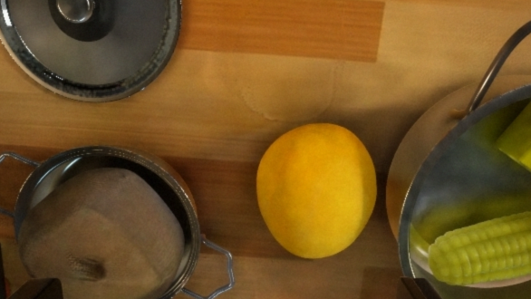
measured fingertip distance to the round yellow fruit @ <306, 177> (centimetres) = 9
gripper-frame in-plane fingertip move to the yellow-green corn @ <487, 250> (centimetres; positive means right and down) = (+13, +3)
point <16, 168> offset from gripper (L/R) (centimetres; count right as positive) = -14
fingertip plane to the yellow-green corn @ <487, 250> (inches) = 4
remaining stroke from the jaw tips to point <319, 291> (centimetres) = 15
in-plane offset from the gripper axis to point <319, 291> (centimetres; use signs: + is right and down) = (+4, +8)
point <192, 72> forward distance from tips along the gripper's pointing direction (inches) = 5
